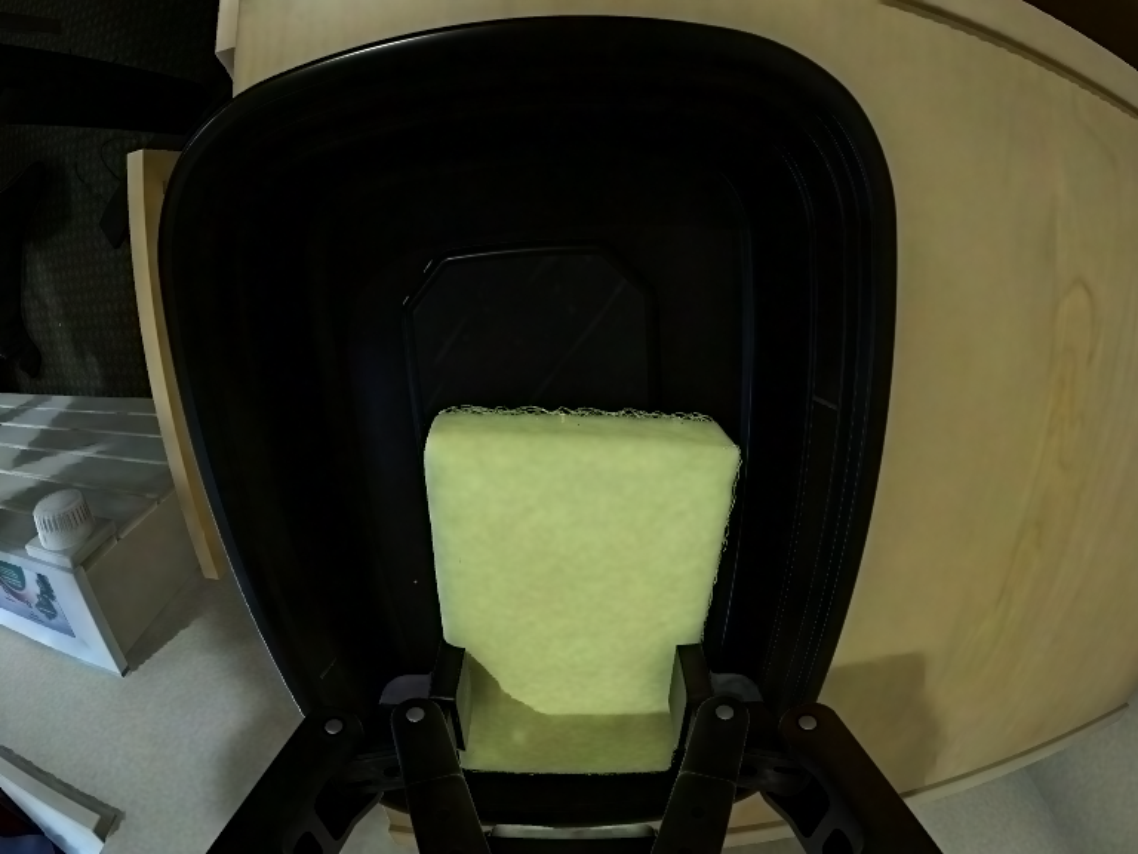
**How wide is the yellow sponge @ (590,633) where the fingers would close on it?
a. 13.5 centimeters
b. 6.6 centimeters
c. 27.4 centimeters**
b. 6.6 centimeters

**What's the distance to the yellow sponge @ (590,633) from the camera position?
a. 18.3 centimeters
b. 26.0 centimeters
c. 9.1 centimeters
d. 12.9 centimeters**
d. 12.9 centimeters

